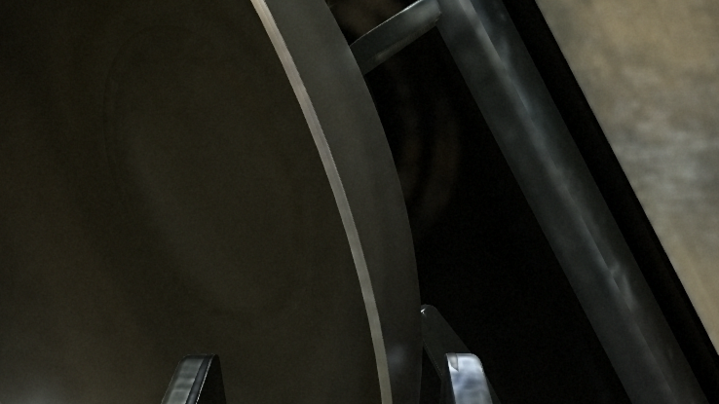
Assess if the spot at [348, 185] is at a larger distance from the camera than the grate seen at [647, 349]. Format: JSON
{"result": false}
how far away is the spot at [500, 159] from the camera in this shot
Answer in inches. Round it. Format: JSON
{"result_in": 7}
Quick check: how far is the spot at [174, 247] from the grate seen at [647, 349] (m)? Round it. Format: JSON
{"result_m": 0.18}
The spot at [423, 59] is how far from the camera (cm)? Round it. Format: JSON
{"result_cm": 20}
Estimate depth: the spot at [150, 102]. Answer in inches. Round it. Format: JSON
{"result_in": 8}
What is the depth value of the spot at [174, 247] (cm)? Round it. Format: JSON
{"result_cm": 23}
